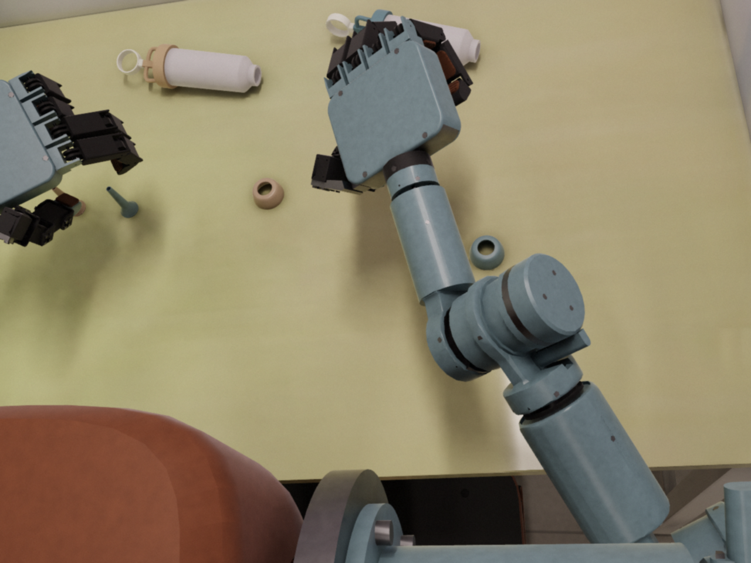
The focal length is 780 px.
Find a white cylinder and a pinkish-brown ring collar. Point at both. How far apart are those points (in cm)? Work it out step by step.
White cylinder: at (229, 69), depth ≈ 96.2 cm
Pinkish-brown ring collar: at (277, 197), depth ≈ 91.4 cm
Gap across the image ≈ 17.5 cm
Depth gap = 96.2 - 91.4 = 4.8 cm
Distance = √(gap across the image² + depth gap²) = √(17.5² + 4.8²) = 18.1 cm
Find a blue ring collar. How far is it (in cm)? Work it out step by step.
Position in the image: (483, 264)
Edges: (474, 241), (498, 265)
Apparent size = √((498 - 474)² + (265 - 241)²) = 34 px
Actual size ≈ 3.7 cm
Distance from the camera = focal length · actual size / apparent size = 780 · 3.7 / 34 = 84.9 cm
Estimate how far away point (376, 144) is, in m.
0.663
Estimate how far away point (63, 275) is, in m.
0.941
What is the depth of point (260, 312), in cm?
87.1
